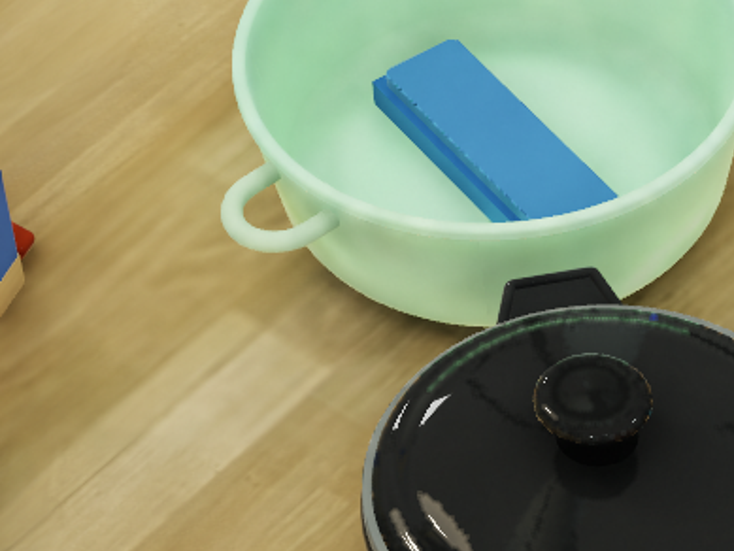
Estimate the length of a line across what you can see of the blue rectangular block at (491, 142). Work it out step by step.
Actual span ≈ 3.2 cm
Edge pixels: (453, 182), (526, 107)
Apparent span = √((526 − 453)² + (182 − 107)²) = 105 px
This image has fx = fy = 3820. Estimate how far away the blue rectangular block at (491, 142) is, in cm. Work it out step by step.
Depth = focal length × actual span ÷ apparent span = 3820 × 3.2 ÷ 105 = 116.4 cm
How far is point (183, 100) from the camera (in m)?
1.188
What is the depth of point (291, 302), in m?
1.127
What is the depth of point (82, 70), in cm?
119.8
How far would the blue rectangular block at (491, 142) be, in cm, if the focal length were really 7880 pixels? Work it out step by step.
Depth = focal length × actual span ÷ apparent span = 7880 × 3.2 ÷ 105 = 240.2 cm
